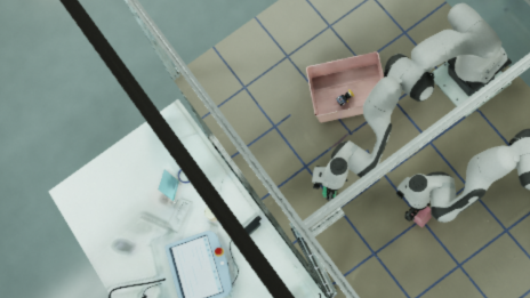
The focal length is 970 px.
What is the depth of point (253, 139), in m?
4.241
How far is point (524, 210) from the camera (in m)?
3.922
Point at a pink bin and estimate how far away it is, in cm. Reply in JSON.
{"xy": [360, 77], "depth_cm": 426.7}
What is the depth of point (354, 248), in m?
3.978
